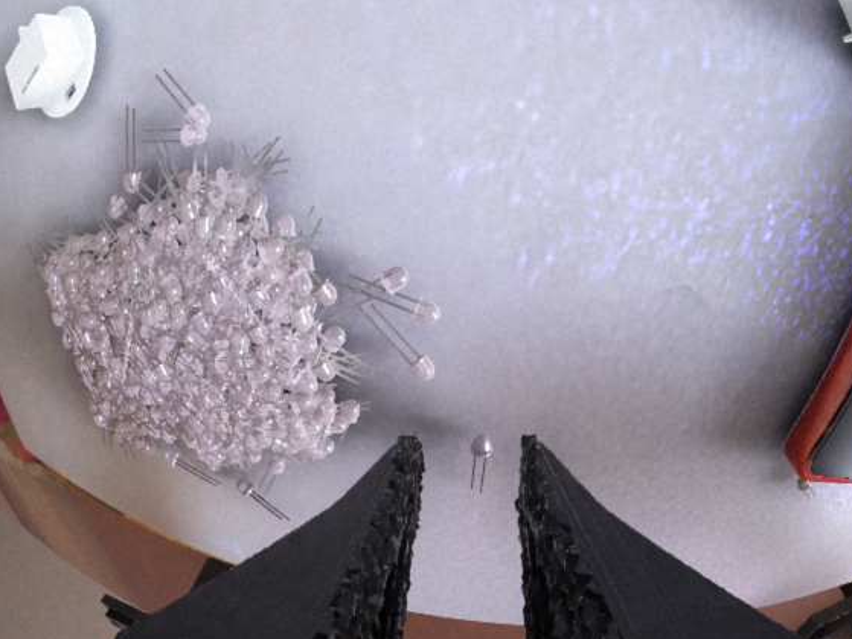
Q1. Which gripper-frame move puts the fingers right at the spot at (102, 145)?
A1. The move is 9.9 cm left, 7.7 cm up and 1.6 cm forward.

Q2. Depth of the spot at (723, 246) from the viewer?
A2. Close to 8.4 cm.

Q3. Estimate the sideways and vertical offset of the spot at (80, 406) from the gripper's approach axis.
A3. The sideways and vertical offset from the gripper's axis to the spot at (80, 406) is 15.6 cm left and 1.7 cm down.

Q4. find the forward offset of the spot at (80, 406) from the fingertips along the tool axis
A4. About 1.7 cm along the axis.

